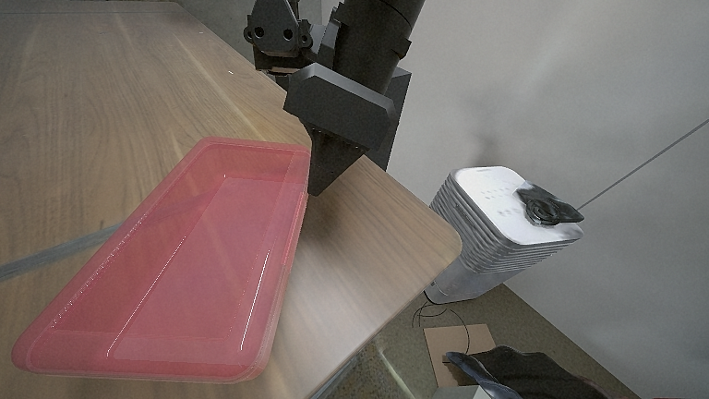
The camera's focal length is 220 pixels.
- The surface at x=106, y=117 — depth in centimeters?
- 33.4 centimetres
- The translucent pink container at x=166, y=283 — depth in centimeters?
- 13.1 centimetres
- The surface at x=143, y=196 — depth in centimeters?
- 24.2 centimetres
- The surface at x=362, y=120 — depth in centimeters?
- 11.5 centimetres
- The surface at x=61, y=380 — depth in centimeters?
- 13.9 centimetres
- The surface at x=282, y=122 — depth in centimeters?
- 37.3 centimetres
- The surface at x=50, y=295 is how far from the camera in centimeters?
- 17.0 centimetres
